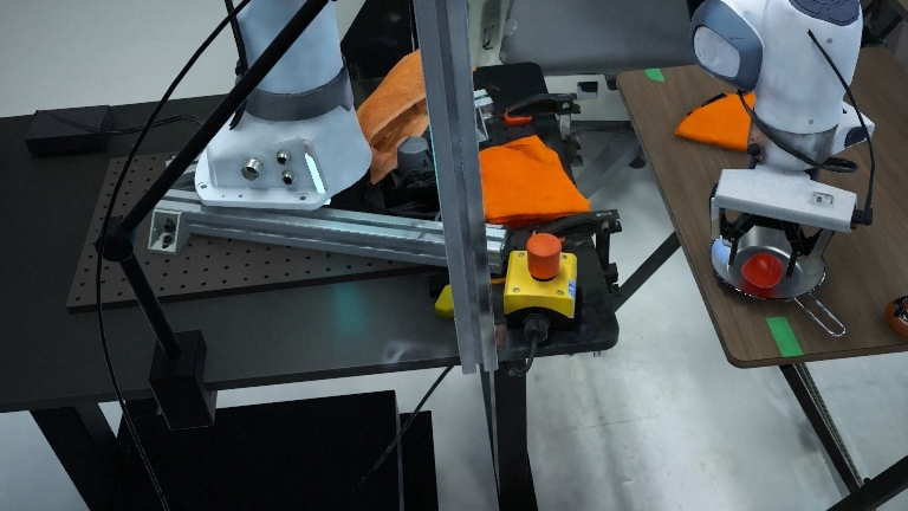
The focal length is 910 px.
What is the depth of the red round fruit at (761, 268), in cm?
105.4
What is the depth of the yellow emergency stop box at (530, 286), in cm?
98.7
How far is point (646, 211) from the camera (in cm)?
231.5
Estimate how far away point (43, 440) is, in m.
1.90
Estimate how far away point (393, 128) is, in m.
1.24
